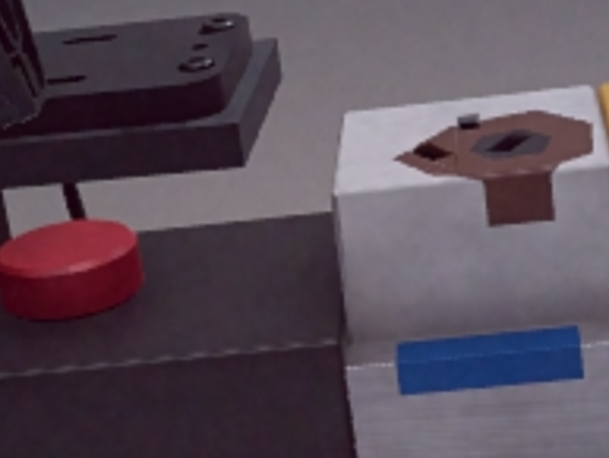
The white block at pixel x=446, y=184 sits 33 cm from the camera.
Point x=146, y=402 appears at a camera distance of 33 cm.
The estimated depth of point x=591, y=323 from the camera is 33 cm.
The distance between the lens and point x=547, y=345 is 32 cm.
